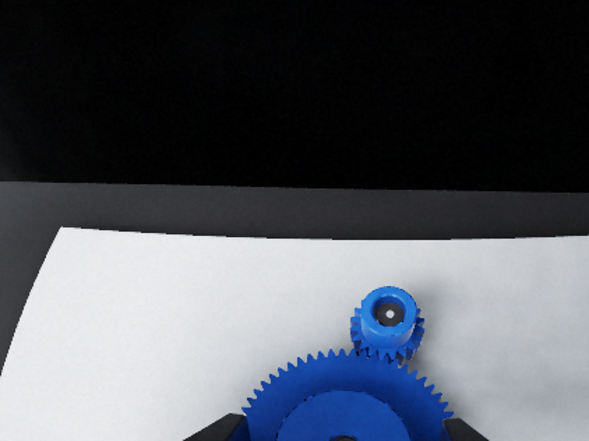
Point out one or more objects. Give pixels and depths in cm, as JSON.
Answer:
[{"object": "small blue gear", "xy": [369, 337], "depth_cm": 10.1}]

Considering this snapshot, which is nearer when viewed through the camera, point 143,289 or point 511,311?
point 511,311

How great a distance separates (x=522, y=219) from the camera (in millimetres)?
140

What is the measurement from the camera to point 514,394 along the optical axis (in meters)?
0.09

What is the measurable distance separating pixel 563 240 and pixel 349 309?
8.8cm

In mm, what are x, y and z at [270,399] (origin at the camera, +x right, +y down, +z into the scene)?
(-8, 50, 99)

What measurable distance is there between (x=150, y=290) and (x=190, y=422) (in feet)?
0.17

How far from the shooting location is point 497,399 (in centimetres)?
9.4

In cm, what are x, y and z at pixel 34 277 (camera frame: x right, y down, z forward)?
(-13.1, 3.0, 15.9)

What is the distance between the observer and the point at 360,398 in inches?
3.37

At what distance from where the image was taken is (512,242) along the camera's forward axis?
0.415 feet

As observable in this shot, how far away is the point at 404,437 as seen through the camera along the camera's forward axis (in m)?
0.08

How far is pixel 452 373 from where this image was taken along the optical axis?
10.3cm

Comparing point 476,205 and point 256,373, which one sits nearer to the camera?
point 256,373

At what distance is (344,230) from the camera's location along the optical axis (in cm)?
15.1

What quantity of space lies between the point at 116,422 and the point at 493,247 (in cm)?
14.8

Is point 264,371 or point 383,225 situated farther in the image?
point 383,225

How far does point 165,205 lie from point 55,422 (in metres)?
0.11
